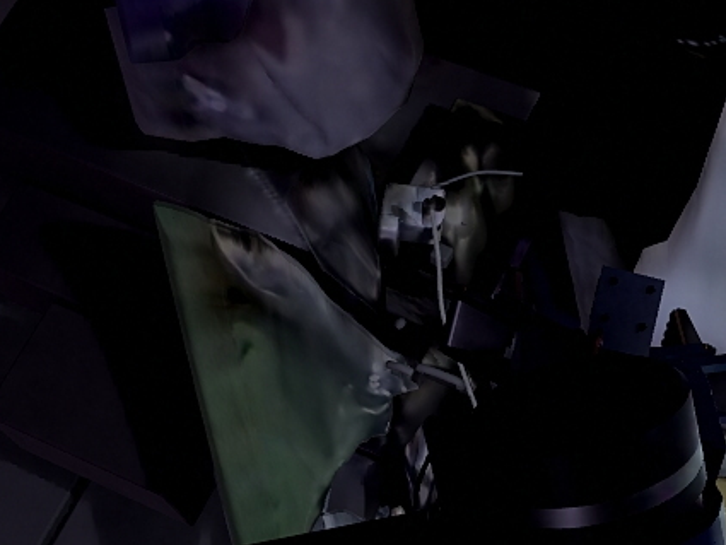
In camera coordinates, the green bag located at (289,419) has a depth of 4.2 feet.
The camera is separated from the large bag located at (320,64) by 4.1 feet.
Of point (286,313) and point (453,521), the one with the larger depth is point (286,313).
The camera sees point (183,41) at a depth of 4.2 feet.
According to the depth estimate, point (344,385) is 4.2 feet from the camera.
